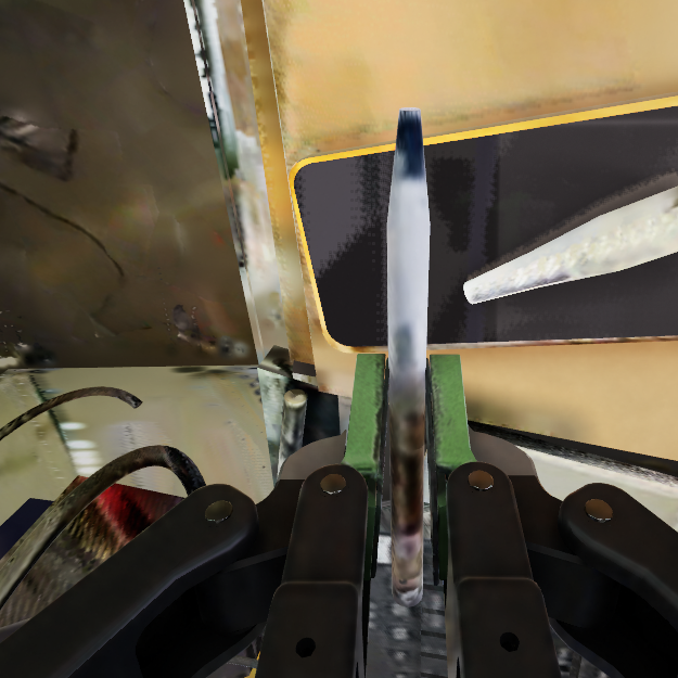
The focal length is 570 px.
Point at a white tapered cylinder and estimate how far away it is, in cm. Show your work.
Pixel: (614, 242)
Edge pixels: (572, 230), (589, 276)
Apparent size = √((589 - 572)² + (276 - 230)²) = 49 px
Physical size ≈ 1.5 cm
Distance from the camera = focal length × physical size / apparent size = 570 × 1.5 / 49 = 17.4 cm
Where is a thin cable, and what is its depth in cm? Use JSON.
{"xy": [122, 394], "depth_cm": 39.0}
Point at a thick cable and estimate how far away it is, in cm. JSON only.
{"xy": [25, 559], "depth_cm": 28.7}
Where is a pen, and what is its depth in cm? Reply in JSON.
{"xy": [401, 315], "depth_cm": 12.4}
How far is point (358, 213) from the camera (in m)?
0.20
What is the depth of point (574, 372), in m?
0.21
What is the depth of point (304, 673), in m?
0.07
